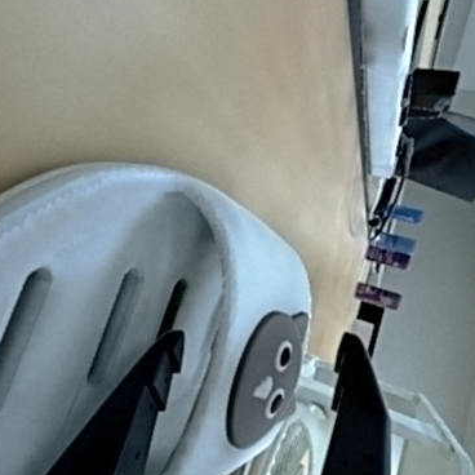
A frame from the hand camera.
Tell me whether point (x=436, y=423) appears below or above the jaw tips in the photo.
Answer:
Point (x=436, y=423) appears below the jaw tips in the photo.
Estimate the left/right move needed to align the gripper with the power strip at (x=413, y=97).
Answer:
16.6 cm right to line up with the power strip at (x=413, y=97).
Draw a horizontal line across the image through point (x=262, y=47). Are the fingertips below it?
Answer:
Yes.
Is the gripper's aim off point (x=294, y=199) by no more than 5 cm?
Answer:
No.
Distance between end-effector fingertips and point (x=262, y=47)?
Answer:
Around 13.8 cm, I'd say.
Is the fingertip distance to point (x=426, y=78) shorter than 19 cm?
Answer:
No.
